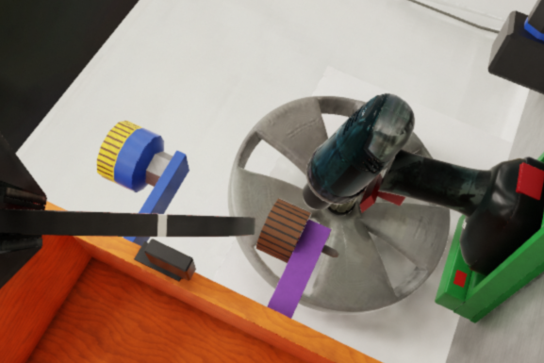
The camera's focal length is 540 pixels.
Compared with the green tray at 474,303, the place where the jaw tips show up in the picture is higher.
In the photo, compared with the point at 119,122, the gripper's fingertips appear lower.
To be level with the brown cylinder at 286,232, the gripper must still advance 213 millimeters.
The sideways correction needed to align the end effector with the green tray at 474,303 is 216 millimeters right.
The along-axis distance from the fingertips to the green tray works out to 299 millimeters.
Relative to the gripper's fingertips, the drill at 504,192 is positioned 222 millimeters right, 19 millimeters up and 237 millimeters forward.
